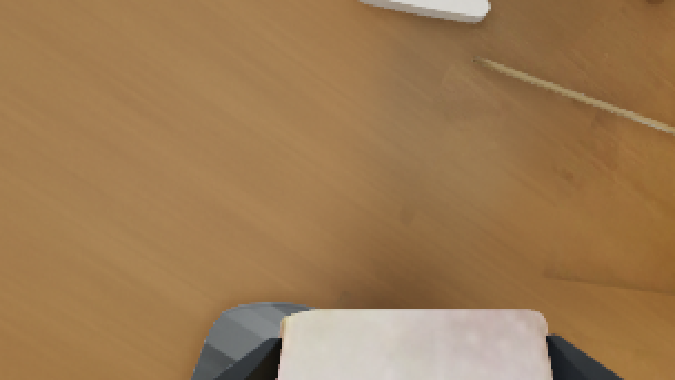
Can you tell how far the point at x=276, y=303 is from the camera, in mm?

238 mm

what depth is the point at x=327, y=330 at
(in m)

0.108 m

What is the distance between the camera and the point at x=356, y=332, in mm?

107 mm

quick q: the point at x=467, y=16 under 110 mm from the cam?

no

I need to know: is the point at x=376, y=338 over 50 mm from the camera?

yes

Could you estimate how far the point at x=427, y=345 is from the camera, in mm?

103 mm

